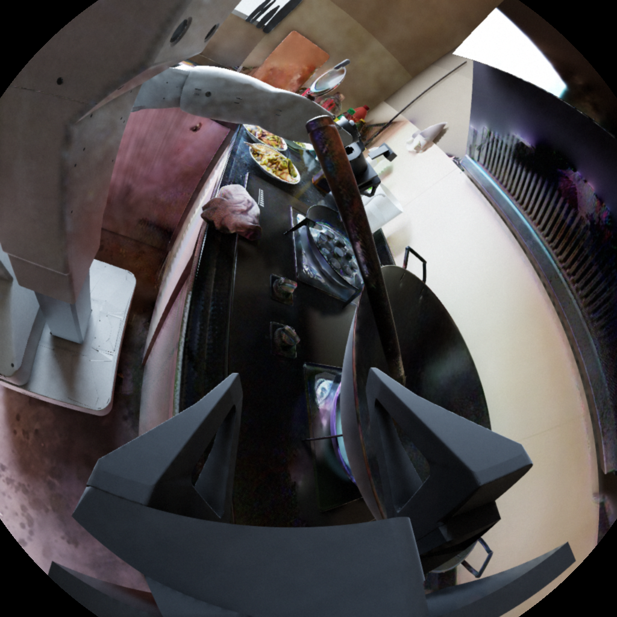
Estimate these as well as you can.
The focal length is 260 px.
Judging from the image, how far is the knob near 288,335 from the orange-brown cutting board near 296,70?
129.6 centimeters
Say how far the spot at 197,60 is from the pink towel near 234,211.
118.4 centimeters
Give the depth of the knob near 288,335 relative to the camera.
37.4 centimeters
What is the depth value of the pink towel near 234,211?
42.5 centimeters
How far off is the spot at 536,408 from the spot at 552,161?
51.4 centimeters
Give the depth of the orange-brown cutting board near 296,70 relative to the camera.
87.2 centimeters
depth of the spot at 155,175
80.3 centimeters
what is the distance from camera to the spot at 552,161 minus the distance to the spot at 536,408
-9.3 centimeters
